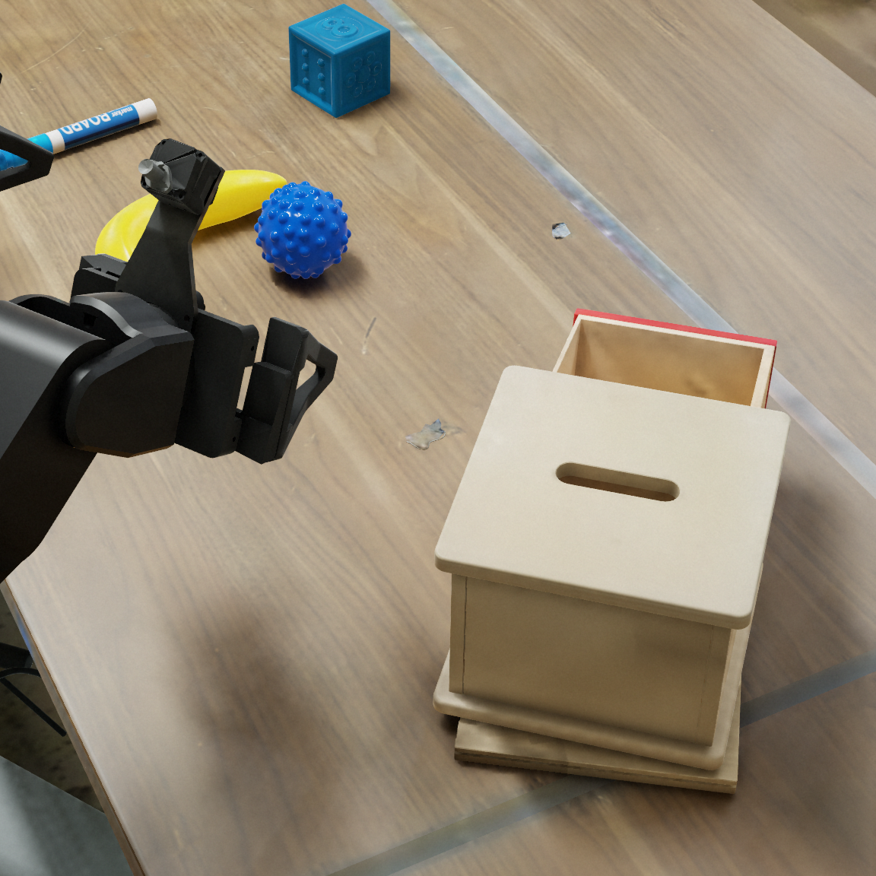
(1) Width across the blue spiky ball, please. Report lengths in feet.
Solution: Approximately 0.2 feet.
(2) For a 0.1 feet opening, is the blue block narrow enough? (Y/N)
Solution: N
(3) Give me the width of the light wooden box @ (631, 601), please. Report lengths in feet.
Solution: It's about 0.5 feet across.
(4) Give an estimate of the distance between the wooden board @ (522, 744) and the blue spiky ball @ (284, 230). Report lengths in feet.
Solution: I get 1.4 feet.
